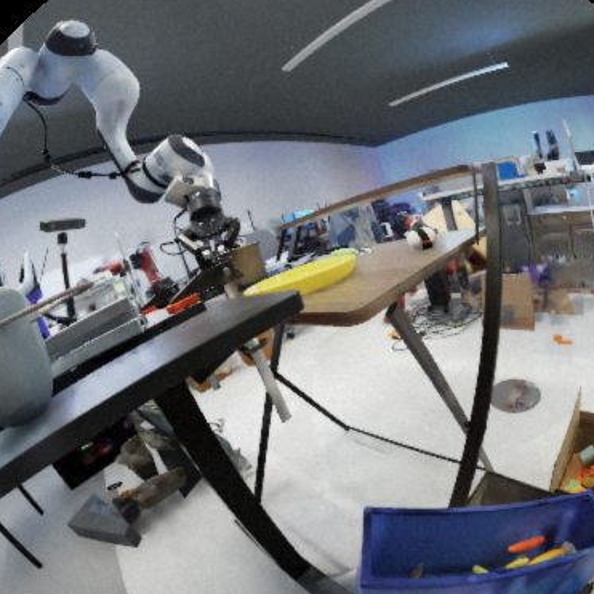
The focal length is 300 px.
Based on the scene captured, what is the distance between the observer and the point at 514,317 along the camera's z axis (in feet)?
4.38

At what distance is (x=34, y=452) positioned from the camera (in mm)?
109

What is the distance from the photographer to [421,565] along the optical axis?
11.29 inches

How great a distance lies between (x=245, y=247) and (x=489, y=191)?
492 millimetres

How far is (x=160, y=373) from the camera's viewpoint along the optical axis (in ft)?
0.56

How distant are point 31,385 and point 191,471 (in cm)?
115.5

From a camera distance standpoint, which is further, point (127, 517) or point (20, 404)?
point (127, 517)

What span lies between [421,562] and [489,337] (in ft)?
1.30

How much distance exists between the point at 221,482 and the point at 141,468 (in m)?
0.75

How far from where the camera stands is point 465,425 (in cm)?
42.4

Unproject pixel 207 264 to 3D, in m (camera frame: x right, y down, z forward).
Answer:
(-0.671, -0.249, 2.154)

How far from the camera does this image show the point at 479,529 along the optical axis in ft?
0.90

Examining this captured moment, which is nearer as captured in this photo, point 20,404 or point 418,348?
point 20,404

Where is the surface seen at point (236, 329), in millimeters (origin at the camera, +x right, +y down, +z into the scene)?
(-43, 22, 205)

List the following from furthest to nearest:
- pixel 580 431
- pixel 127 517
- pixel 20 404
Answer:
pixel 127 517 > pixel 580 431 > pixel 20 404

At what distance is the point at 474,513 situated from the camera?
10.78 inches

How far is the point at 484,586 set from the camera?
16.4 cm
